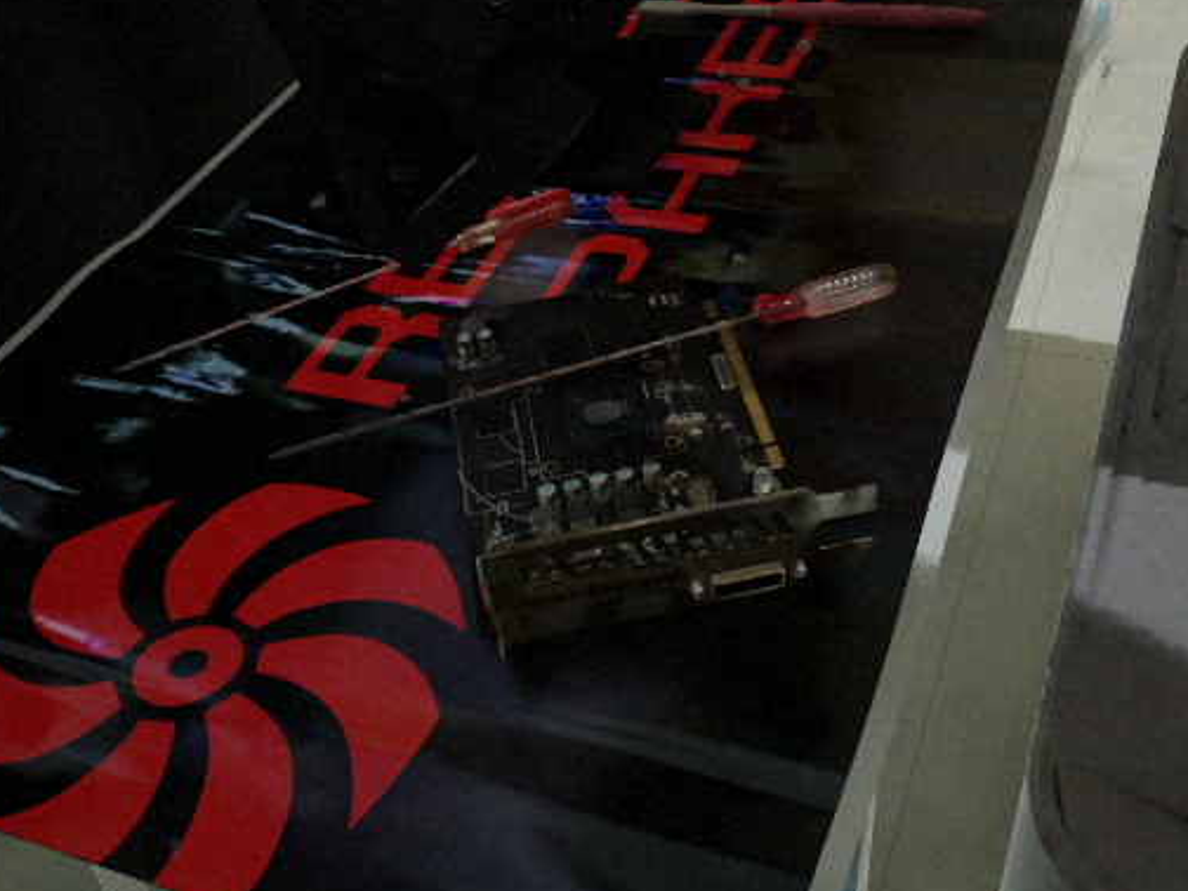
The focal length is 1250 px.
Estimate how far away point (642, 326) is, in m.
0.491
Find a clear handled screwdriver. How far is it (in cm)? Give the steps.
Pixel: (809, 305)
Edge pixels: (273, 453), (895, 275)
Size in pixels = sqrt((895 - 273)^2 + (453 - 275)^2) = 647 px
Actual size ≈ 24.5 cm
Depth = focal length * actual size / size in pixels = 1250 * 24.5 / 647 = 47.3 cm
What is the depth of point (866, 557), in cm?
39.6
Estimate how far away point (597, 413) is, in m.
0.456
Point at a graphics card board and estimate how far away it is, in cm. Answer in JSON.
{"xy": [569, 555], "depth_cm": 37.1}
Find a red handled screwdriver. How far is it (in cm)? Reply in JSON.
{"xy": [522, 222], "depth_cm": 54.2}
